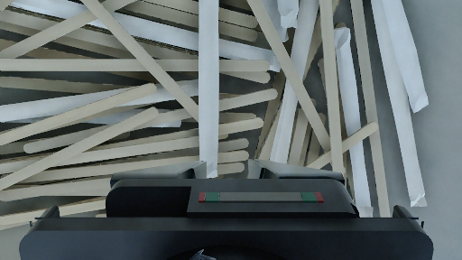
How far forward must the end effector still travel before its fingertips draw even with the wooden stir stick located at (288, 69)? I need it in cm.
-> 2.1 centimeters
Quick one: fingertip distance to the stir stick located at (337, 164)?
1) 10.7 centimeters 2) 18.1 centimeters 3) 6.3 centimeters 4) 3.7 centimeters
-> 3
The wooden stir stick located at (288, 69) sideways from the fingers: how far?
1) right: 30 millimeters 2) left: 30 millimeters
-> 1
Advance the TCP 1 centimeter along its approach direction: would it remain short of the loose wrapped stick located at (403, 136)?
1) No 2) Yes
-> 2
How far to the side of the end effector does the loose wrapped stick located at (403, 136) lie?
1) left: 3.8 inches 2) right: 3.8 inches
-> 2
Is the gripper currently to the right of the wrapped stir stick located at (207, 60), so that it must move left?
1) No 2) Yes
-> 2
